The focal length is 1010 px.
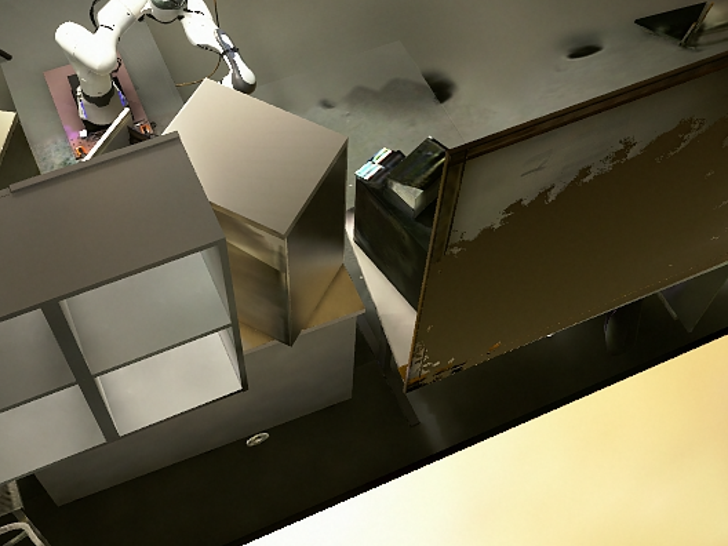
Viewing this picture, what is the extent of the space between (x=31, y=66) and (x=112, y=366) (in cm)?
207.4

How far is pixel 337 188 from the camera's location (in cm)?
299.8

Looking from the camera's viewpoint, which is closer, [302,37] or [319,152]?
[319,152]

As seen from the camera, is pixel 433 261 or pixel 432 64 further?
pixel 432 64

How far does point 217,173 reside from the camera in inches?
110.28

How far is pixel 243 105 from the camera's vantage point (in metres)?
2.928

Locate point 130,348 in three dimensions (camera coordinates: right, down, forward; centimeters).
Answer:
(-54.3, 17.5, 232.6)

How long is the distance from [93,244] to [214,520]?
6.872 ft

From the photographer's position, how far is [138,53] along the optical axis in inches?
157.33

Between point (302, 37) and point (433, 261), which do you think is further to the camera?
point (302, 37)

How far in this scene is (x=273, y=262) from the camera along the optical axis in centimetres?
286.4

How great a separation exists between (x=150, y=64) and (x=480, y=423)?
196.4cm

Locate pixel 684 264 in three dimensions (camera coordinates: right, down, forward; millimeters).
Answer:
(1075, -30, 3402)

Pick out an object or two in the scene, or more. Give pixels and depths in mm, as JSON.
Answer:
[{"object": "box", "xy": [419, 190], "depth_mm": 3178}]

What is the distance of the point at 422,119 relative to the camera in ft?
16.185

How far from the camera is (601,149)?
249.4 centimetres

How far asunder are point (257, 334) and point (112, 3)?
127.4 cm

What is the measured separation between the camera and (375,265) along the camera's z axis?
3633 mm
